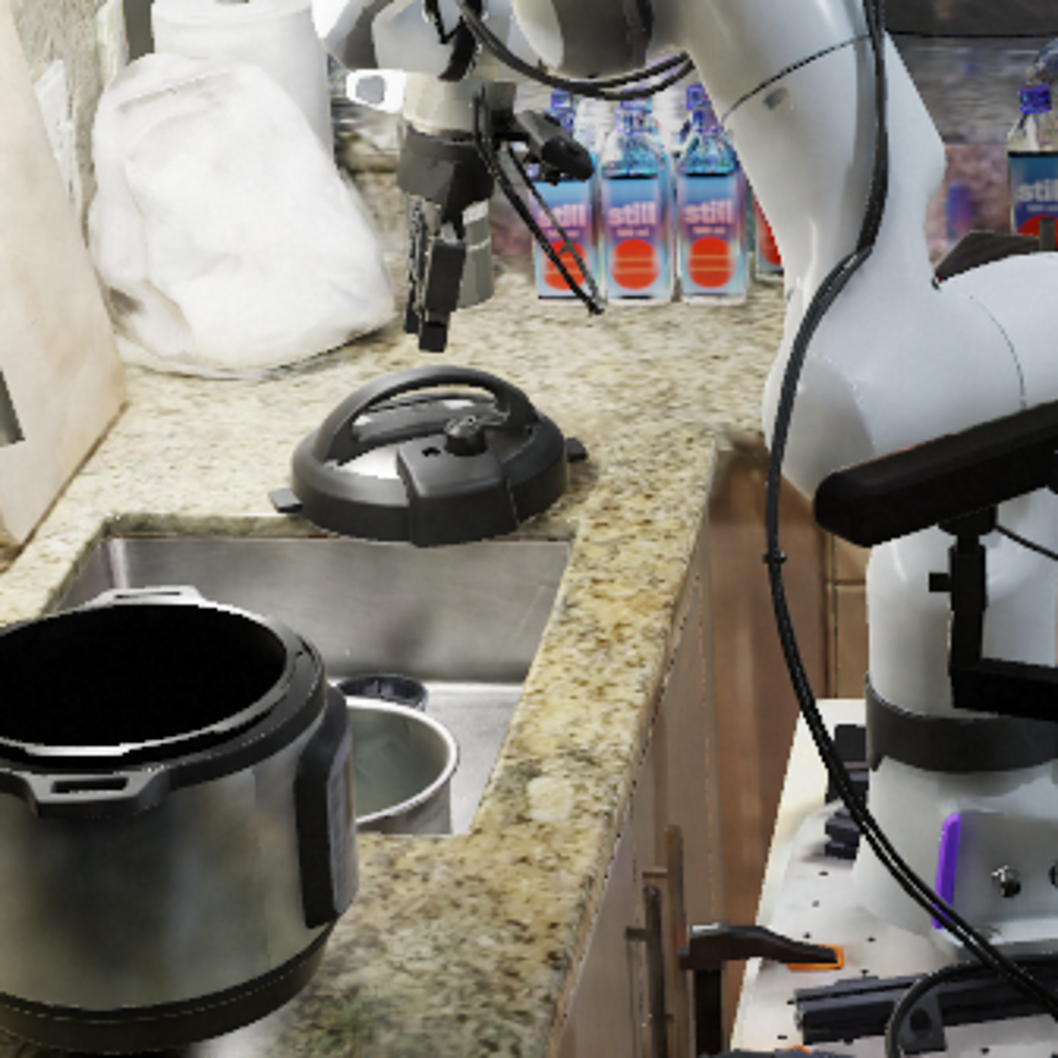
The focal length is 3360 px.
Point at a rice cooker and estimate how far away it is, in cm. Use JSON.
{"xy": [86, 889], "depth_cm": 189.2}
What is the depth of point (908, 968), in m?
2.066
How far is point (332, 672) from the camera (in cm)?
273.8
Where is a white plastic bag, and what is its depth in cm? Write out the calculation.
Position in the image: (231, 203)
Endpoints: (168, 53), (273, 368)
Apparent size = √((273 - 168)² + (368 - 53)²) = 332 px
True size ≈ 31.3 cm
Depth = focal length × true size / apparent size = 3360 × 31.3 / 332 = 316.8 cm
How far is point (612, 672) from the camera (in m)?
2.385
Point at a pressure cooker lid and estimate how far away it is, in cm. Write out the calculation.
Position in the image: (410, 495)
Endpoints: (293, 456), (588, 456)
Apparent size = 588 - 293 = 295 px
True size ≈ 24.0 cm
Depth = focal length × true size / apparent size = 3360 × 24.0 / 295 = 273.4 cm
